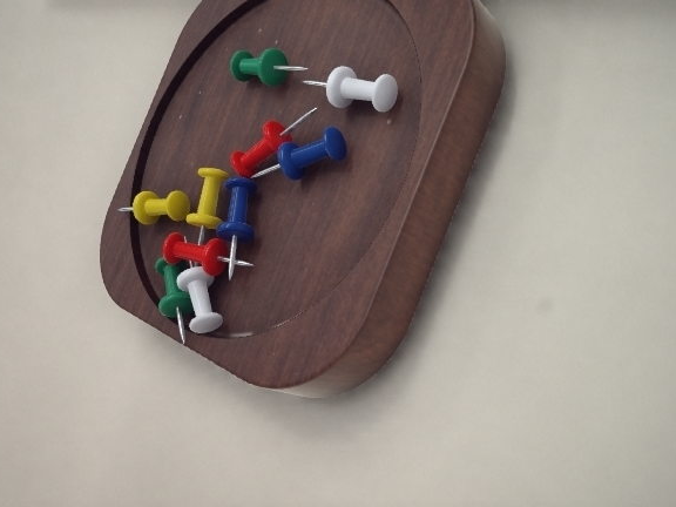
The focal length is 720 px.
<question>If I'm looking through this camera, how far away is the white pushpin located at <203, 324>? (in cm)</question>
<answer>14.7 cm</answer>
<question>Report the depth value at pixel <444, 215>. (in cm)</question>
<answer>13.5 cm</answer>
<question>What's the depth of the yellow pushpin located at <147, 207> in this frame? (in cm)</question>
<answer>16.8 cm</answer>
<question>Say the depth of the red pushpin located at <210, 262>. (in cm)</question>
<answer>14.9 cm</answer>
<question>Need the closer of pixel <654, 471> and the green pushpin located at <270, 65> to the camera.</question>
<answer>pixel <654, 471></answer>
